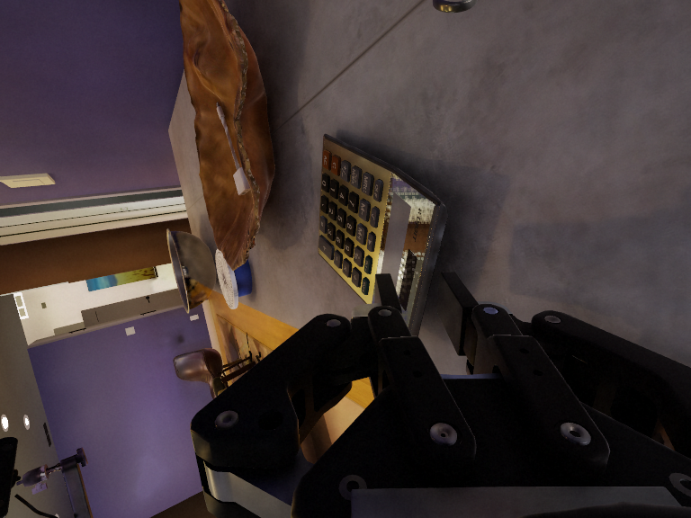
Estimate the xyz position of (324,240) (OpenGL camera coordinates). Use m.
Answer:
(-0.017, 0.015, -0.293)

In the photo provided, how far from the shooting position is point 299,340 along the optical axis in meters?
0.108

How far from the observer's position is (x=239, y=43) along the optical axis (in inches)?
10.48

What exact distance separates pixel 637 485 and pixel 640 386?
39 mm

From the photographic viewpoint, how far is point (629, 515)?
3.5 centimetres

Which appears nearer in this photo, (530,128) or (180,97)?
(530,128)

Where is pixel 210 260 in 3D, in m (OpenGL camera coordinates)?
(-0.302, -0.003, -0.792)

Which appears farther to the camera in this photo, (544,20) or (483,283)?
(483,283)

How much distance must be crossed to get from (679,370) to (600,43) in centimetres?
10.5

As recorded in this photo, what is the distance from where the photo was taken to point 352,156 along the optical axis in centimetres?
23.5

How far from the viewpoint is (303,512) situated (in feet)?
0.205

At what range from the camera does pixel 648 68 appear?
111mm

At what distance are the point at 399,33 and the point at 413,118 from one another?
4.5 cm

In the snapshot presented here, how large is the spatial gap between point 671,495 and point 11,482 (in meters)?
0.949

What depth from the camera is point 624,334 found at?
13.2 centimetres

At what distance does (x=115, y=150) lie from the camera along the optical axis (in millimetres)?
1064
